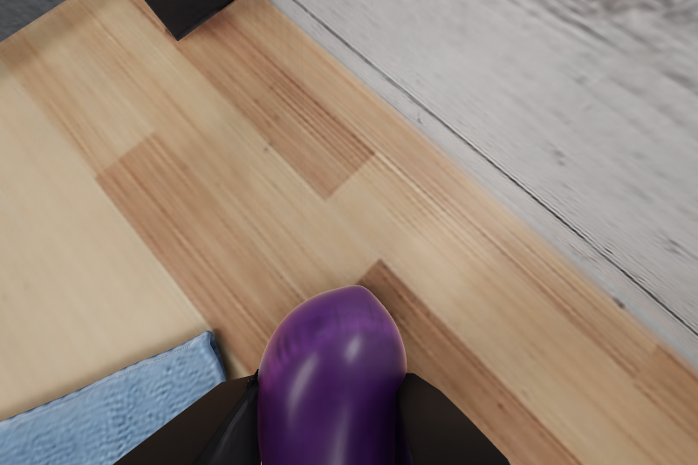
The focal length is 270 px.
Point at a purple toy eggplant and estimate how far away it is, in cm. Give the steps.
Location: (325, 352)
Edges: (261, 462), (394, 457)
Size in pixels = sqrt((394 - 261)^2 + (462 - 457)^2) = 133 px
True size ≈ 3.0 cm
Depth = focal length * true size / size in pixels = 270 * 3.0 / 133 = 6.1 cm
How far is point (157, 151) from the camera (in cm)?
11.4
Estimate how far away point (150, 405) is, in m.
0.086
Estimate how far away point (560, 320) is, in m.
0.097
